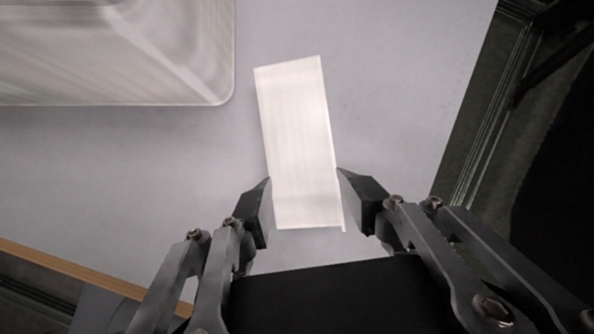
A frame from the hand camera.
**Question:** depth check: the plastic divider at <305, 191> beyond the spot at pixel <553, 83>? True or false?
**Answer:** false

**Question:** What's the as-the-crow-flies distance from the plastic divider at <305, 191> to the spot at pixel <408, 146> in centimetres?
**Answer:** 10.5

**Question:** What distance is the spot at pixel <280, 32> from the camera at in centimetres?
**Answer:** 16.2

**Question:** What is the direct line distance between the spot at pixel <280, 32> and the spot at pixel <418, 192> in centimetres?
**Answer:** 19.3

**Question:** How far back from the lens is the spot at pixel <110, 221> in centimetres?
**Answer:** 16.4

